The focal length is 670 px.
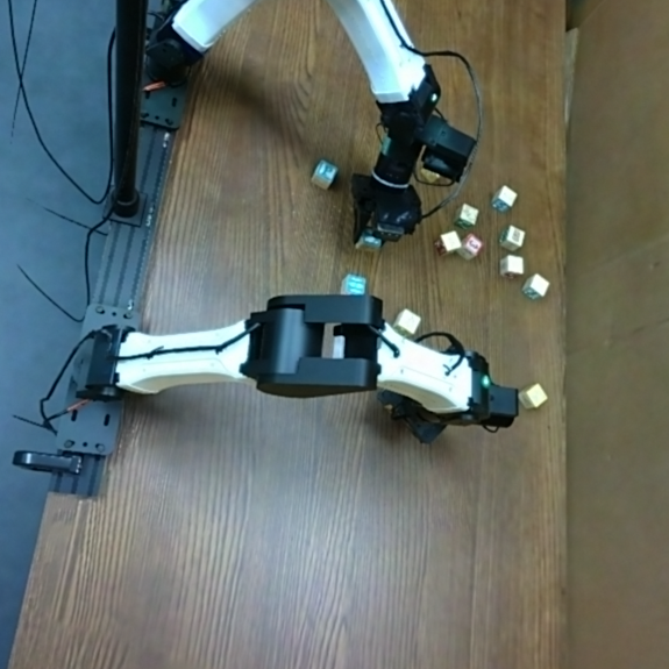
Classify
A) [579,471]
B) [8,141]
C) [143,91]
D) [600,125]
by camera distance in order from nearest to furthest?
[143,91]
[579,471]
[600,125]
[8,141]

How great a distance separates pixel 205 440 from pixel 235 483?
75 millimetres

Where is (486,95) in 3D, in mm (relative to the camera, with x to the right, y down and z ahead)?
(302, -471, 1296)

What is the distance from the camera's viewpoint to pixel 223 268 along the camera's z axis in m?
1.05

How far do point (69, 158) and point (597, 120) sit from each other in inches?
50.82

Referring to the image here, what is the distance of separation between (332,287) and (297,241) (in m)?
0.10

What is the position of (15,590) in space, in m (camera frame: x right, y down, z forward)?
(-0.683, 0.550, 1.503)

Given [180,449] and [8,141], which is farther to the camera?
[8,141]

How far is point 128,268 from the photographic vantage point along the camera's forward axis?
38.86 inches

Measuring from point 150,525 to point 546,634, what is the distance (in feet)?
2.11

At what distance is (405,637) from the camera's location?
1.00 meters

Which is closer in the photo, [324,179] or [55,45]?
[324,179]

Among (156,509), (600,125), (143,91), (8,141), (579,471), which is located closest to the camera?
(156,509)

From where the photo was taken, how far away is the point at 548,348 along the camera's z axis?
3.931 feet

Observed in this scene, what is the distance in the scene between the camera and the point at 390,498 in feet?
3.41

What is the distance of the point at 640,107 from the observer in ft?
3.80

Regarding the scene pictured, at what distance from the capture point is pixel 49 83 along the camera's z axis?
1791mm

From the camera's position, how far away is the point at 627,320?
1.07 metres

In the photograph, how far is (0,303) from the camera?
162.9 centimetres

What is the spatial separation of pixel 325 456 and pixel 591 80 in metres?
0.96

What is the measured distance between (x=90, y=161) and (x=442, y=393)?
54.37 inches

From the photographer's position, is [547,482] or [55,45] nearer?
[547,482]

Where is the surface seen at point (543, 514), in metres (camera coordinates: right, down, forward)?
(0.353, 0.304, 1.115)
